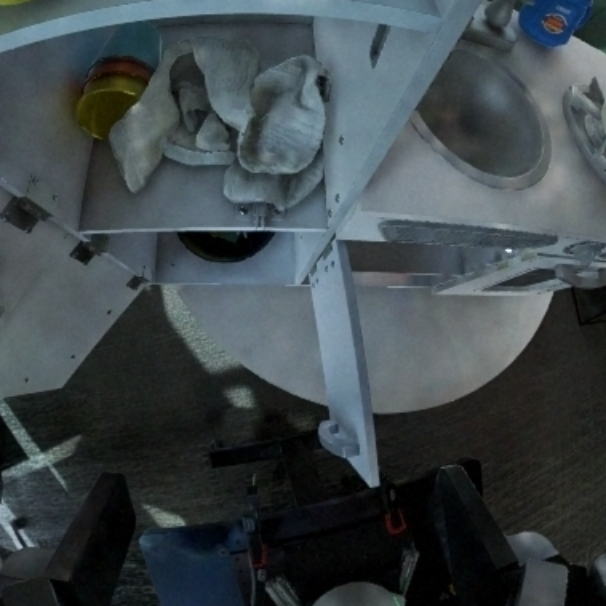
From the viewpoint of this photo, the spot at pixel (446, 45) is 112 mm away.
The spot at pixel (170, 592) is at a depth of 480 mm.
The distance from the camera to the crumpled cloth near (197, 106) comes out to 301 mm.
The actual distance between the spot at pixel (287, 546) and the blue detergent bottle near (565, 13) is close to 802 mm.
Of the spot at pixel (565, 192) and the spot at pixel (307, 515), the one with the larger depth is the spot at pixel (307, 515).
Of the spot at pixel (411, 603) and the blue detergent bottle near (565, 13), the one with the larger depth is the spot at pixel (411, 603).
